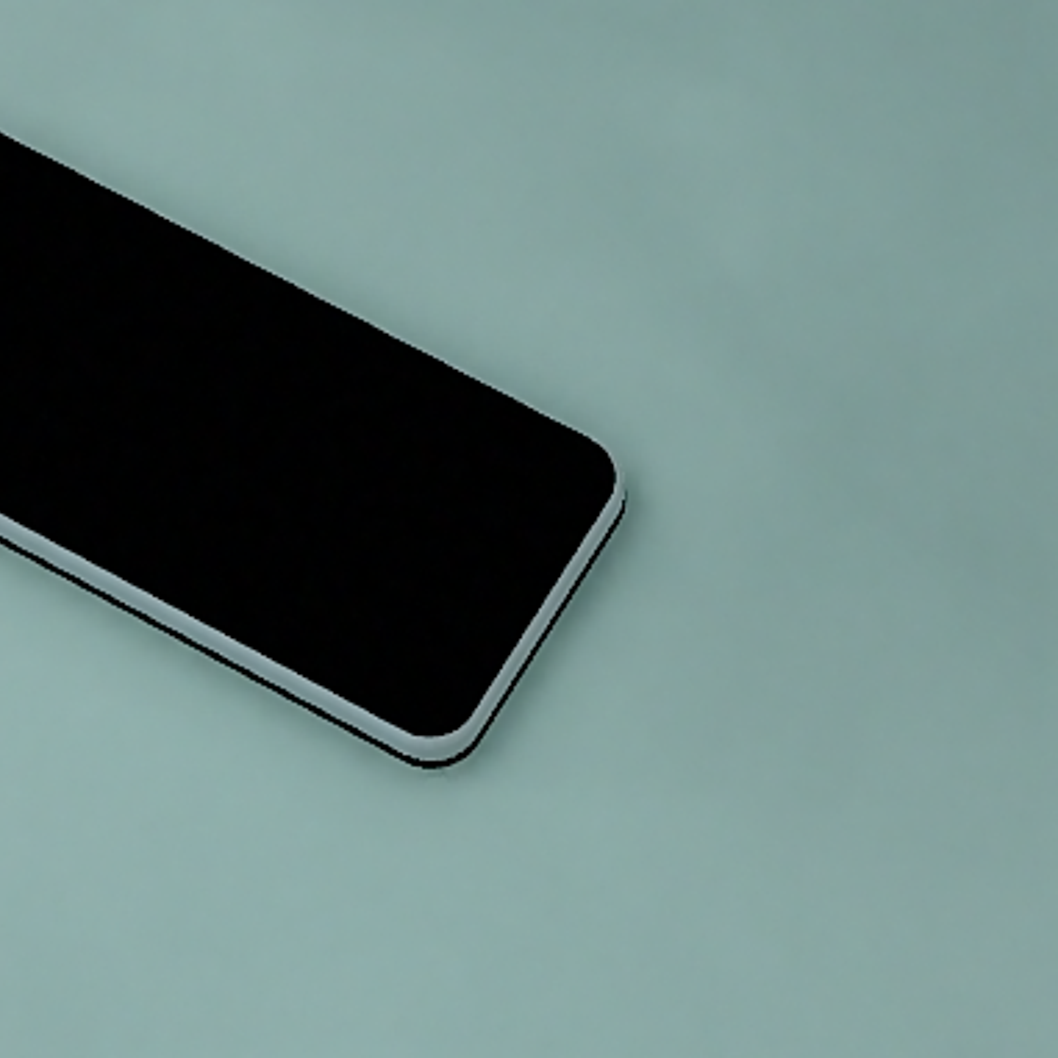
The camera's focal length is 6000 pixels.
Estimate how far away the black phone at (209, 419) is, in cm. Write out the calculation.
True span: about 7.2 cm
Endpoints: (111, 603), (285, 279)
Apparent span = sqrt((285 - 111)^2 + (603 - 279)^2) = 368 px
Distance = focal length * true span / apparent span = 6000 * 7.2 / 368 = 117.4 cm
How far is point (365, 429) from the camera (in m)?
1.11
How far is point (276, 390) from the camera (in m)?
1.12
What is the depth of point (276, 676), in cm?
109.9
